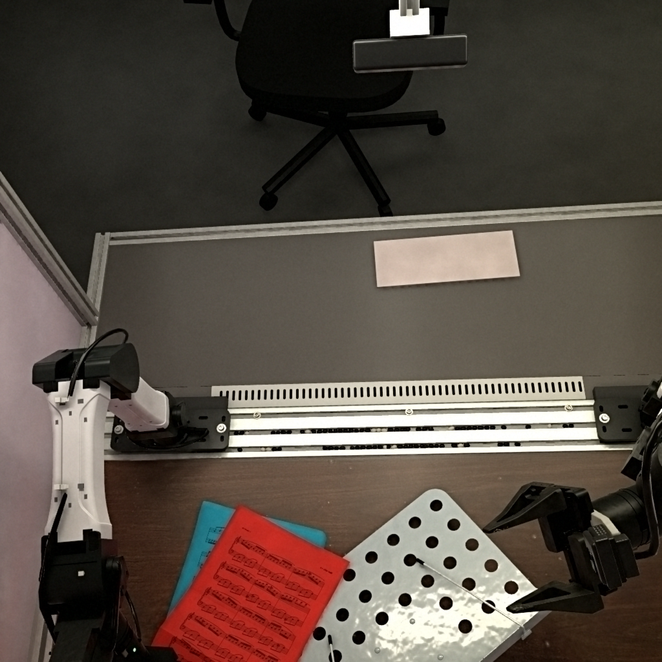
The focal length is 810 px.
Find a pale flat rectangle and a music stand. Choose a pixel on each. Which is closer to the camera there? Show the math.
Pale flat rectangle: pixel (395, 257), depth ≈ 151.4 cm
Music stand: pixel (421, 628), depth ≈ 116.6 cm
Depths: 116.6 < 151.4
Closer: music stand
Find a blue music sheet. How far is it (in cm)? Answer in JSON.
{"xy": [206, 523], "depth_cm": 131.5}
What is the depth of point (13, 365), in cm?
123.0
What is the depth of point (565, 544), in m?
0.804
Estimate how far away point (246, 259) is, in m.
1.548
